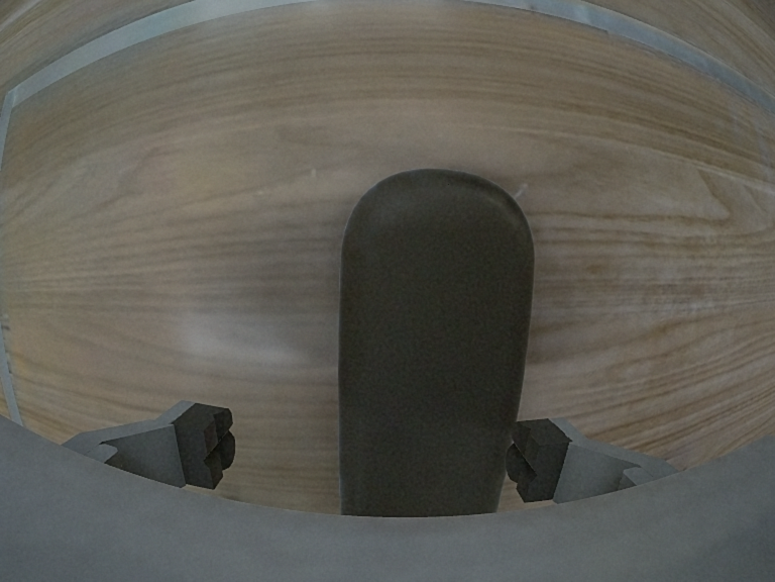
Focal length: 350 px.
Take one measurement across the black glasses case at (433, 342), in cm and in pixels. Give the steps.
True size ≈ 6.0 cm
Endpoints: (338, 340), (527, 345)
Size in pixels = √((527 - 338)² + (345 - 340)²) = 189 px
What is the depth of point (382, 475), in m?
0.106
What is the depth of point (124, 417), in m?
0.138
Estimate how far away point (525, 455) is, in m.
0.077
